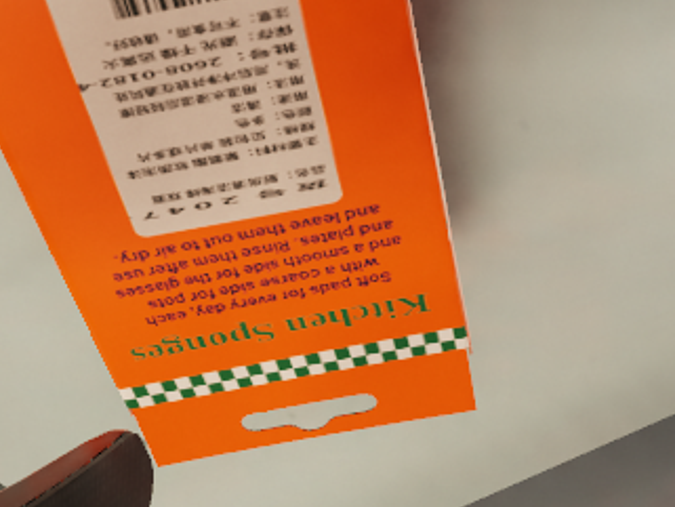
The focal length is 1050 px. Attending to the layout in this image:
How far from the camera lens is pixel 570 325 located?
0.27m

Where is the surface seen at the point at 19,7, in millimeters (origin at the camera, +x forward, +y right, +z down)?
(158, -47, -37)

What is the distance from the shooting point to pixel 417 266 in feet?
0.63

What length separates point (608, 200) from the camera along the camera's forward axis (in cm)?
24.2

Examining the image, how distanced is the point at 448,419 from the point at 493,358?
0.081 feet

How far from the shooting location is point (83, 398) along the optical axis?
10.82 inches

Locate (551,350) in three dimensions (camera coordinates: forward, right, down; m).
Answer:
(0.271, 0.056, 0.025)

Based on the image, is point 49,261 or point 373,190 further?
point 49,261

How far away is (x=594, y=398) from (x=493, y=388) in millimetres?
29

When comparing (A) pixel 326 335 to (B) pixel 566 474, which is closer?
(A) pixel 326 335

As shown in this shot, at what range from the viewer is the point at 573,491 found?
1.075 ft

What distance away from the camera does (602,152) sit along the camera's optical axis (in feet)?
0.77

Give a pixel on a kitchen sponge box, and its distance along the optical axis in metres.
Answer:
(156, 116), 0.171 metres

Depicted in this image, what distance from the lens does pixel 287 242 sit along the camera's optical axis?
188 millimetres

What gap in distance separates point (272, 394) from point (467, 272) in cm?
6.6

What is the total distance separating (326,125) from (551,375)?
0.13m

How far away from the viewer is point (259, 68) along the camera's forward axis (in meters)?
0.17

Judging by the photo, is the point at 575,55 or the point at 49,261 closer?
the point at 575,55
